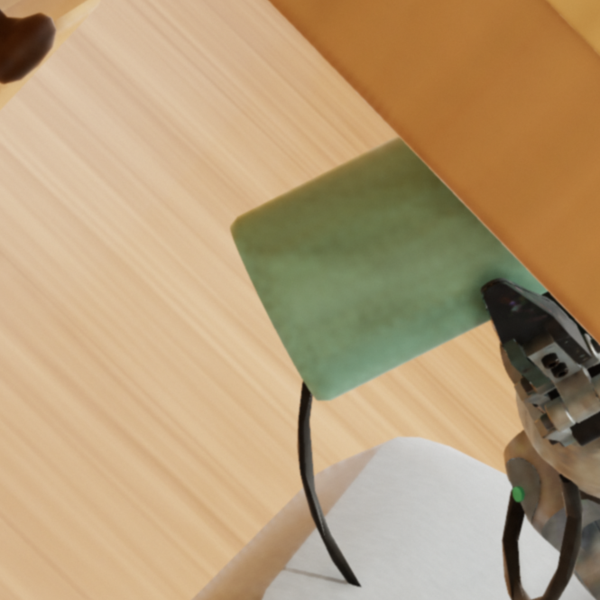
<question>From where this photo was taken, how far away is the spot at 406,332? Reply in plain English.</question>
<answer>Looks like 1.39 m.</answer>
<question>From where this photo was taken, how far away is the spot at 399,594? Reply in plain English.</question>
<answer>Looks like 1.90 m.</answer>
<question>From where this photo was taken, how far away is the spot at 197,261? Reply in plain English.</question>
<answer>Looks like 3.03 m.</answer>
